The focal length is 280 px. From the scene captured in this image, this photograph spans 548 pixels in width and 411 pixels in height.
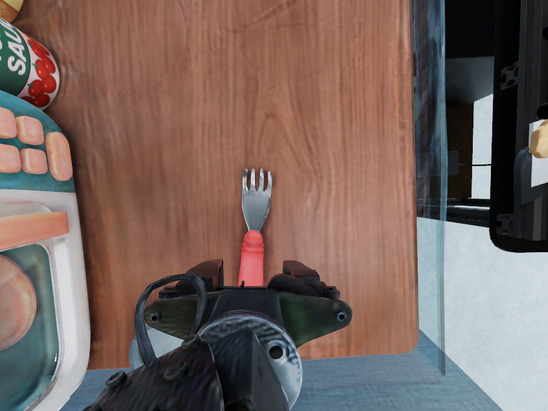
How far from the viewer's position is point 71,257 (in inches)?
8.69

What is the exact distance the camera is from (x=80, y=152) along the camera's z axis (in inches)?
9.43

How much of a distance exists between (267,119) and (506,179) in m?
0.24

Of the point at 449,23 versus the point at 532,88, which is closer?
the point at 532,88

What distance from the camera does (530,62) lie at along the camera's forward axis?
0.843ft

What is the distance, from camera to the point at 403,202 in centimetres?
25.4

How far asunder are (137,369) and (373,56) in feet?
0.90

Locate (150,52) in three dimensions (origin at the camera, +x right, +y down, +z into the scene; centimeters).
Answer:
(-10.7, -13.1, 23.9)

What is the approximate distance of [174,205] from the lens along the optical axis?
0.804 ft

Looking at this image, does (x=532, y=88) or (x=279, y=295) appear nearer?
(x=279, y=295)

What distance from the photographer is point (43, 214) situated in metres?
0.18

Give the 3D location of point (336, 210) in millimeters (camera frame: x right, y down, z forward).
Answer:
(54, 5, 251)

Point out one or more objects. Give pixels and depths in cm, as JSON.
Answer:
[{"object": "fork", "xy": [248, 270], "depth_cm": 23.5}]

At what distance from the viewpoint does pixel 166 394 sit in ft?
0.20

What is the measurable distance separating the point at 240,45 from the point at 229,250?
0.18m

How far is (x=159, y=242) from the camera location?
0.25 metres

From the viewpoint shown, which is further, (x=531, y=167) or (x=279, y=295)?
(x=531, y=167)

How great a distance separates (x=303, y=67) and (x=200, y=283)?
0.21 meters
